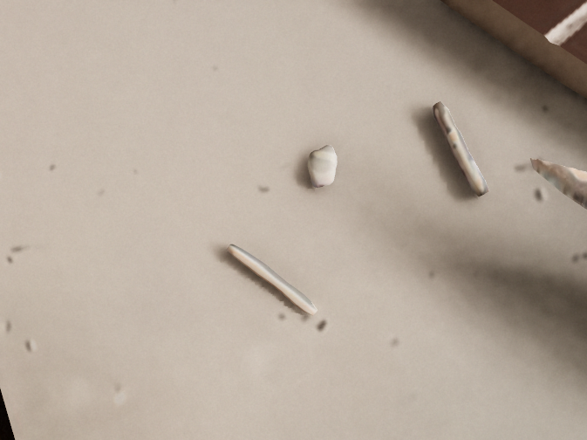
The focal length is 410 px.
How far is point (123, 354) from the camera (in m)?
0.146
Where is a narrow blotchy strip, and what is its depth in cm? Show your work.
Pixel: (467, 171)
Edges: (436, 103), (482, 194)
Size in pixels = √((482 - 436)² + (194 - 103)²) = 102 px
True size ≈ 3.5 cm
Depth = focal length × true size / size in pixels = 410 × 3.5 / 102 = 14.1 cm
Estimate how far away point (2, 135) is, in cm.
14.7
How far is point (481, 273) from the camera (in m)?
0.142
